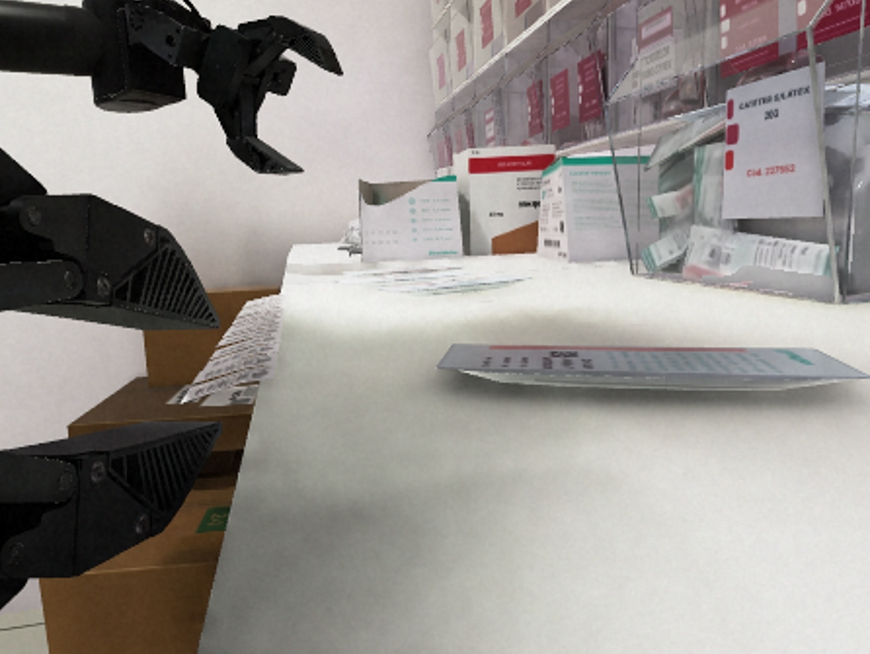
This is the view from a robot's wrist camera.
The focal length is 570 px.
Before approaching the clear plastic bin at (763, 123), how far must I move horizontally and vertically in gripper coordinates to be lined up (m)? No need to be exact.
The alignment correction needed for the clear plastic bin at (763, 123) in the gripper's own frame is 0.28 metres to the right and 0.14 metres up.
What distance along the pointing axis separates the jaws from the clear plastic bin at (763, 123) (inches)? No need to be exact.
The clear plastic bin at (763, 123): 6 inches.
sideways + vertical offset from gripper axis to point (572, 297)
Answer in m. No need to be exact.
The in-plane displacement from the gripper axis to point (572, 297) amounts to 0.18 metres to the right and 0.05 metres up.
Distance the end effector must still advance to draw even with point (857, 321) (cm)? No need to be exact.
Approximately 10 centimetres.
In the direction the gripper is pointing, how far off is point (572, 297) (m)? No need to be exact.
Approx. 0.21 metres.
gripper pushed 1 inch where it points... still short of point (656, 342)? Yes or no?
yes
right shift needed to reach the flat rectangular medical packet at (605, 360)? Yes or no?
yes
